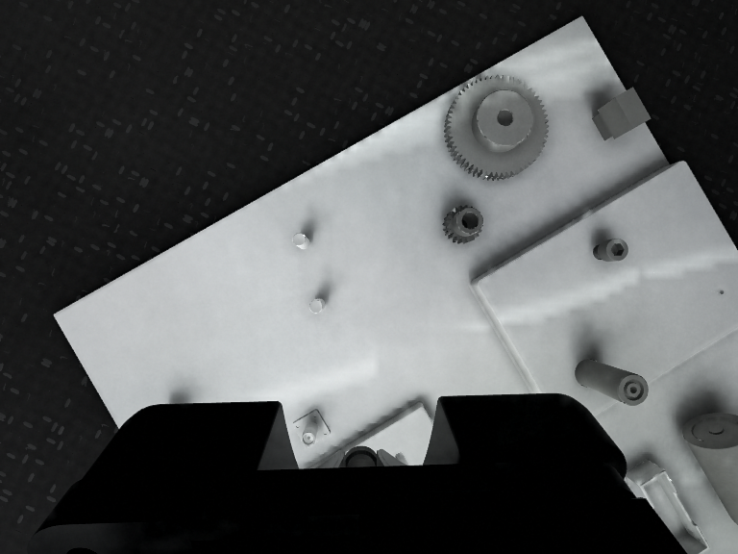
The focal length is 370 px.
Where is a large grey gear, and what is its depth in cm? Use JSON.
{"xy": [502, 109], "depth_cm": 21.4}
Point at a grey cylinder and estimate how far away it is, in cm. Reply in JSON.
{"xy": [622, 380], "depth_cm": 18.3}
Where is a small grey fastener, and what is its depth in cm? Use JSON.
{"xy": [617, 245], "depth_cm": 20.9}
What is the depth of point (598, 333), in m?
0.22
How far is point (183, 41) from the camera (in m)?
0.23
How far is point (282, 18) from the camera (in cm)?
23.7
